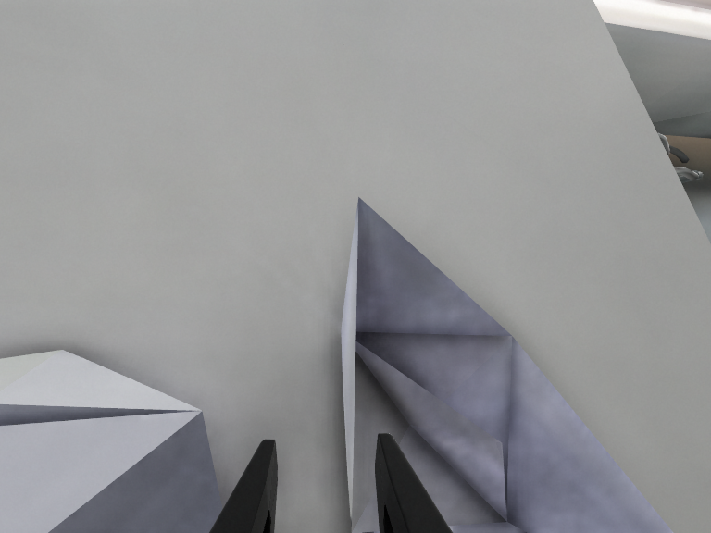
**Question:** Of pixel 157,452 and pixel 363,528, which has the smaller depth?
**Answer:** pixel 157,452

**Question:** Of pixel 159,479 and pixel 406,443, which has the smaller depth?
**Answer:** pixel 159,479

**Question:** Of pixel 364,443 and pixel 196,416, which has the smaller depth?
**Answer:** pixel 196,416

